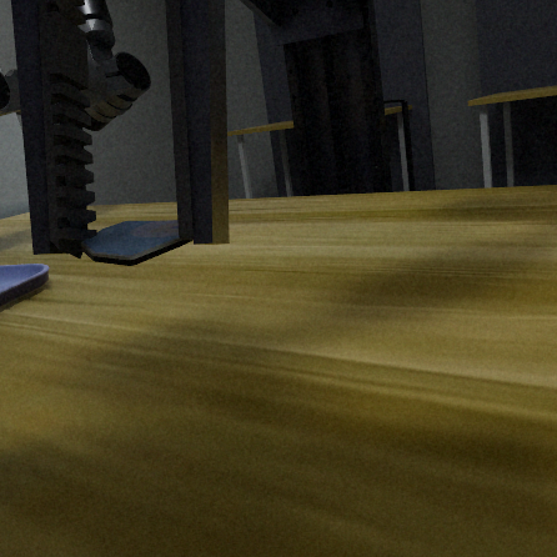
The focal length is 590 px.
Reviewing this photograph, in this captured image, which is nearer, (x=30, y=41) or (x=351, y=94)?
(x=30, y=41)

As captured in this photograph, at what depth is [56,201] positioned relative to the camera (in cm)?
11.1

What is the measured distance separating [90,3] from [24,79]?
817 millimetres

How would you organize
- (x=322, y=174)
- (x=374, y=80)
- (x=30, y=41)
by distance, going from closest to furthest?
(x=30, y=41)
(x=374, y=80)
(x=322, y=174)

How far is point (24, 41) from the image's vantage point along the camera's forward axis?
0.110 m

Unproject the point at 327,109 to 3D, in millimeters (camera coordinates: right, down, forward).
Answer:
(80, -274, 939)

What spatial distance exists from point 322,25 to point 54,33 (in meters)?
0.799

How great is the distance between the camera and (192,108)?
0.105 metres

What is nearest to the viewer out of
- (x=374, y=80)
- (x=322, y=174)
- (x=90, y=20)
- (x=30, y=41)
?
(x=30, y=41)

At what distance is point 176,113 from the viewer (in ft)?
0.348

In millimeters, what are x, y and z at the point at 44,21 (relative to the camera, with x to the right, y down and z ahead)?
(-45, -50, 109)

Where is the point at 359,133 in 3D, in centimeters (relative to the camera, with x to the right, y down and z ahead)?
(12.8, -23.2, 93.0)

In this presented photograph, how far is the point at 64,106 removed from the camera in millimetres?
111

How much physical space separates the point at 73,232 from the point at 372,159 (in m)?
0.824

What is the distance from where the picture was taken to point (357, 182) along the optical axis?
957 millimetres

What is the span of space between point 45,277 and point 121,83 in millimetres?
435

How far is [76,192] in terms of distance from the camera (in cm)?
11.4

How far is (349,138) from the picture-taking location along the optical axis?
939 millimetres

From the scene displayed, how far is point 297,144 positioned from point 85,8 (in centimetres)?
37.5

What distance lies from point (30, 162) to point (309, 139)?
865 millimetres

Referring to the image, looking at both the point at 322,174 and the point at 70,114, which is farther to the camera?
the point at 322,174

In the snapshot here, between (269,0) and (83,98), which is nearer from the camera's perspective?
(83,98)

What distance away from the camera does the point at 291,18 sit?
849mm
